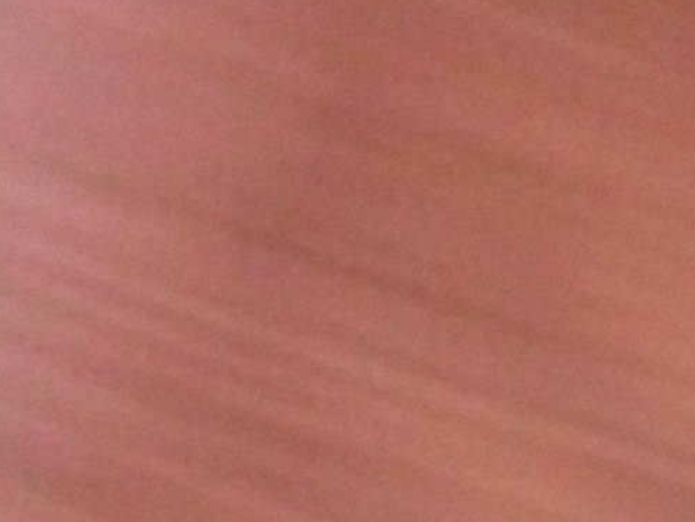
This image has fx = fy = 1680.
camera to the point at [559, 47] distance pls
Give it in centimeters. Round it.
14 centimeters

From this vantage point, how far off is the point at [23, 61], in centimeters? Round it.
14 centimeters

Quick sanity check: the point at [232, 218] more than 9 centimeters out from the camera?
yes

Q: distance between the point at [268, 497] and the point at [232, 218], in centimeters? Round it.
3 centimeters

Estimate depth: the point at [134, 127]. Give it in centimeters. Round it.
14 centimeters

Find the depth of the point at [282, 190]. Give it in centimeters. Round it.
14 centimeters

